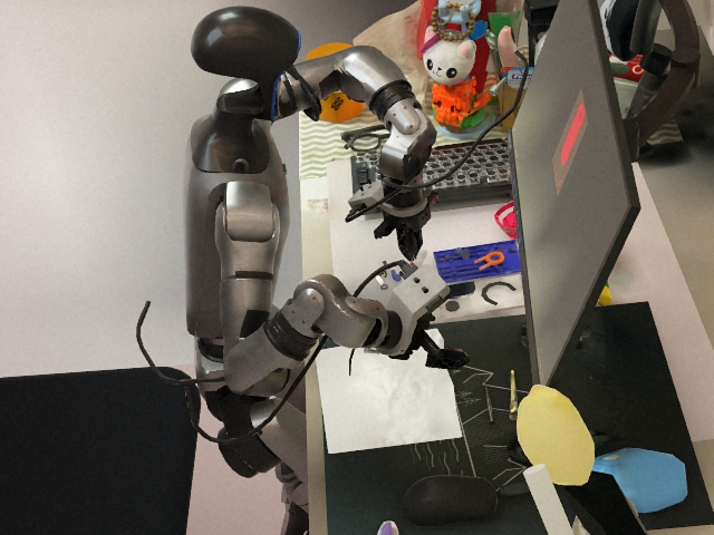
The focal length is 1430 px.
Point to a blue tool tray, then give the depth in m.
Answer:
(511,265), 2.175 m

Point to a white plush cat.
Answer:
(452, 55)

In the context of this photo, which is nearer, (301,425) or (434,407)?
(434,407)

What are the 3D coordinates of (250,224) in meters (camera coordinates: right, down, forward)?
(-0.135, -0.054, 1.807)

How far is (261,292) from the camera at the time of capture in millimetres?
1797

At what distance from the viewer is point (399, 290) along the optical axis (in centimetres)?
175.2

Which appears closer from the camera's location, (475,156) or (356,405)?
(356,405)

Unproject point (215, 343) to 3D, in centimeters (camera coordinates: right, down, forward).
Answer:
(-20.7, 11.2, 209.1)

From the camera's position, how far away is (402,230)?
206.5 centimetres

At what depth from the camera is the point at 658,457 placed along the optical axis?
1.83m

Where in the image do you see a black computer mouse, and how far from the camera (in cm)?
(460, 503), 179.9 cm

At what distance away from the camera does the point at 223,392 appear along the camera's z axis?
212.2 centimetres

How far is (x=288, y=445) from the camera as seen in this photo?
6.804ft

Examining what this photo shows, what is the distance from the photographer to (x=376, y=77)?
2.03 metres

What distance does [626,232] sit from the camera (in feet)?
5.17

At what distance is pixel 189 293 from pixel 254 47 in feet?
1.23

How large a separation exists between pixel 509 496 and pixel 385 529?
16.7 cm

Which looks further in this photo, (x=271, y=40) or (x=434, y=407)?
(x=434, y=407)

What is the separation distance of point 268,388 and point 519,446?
1.169ft

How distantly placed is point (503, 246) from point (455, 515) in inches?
21.40
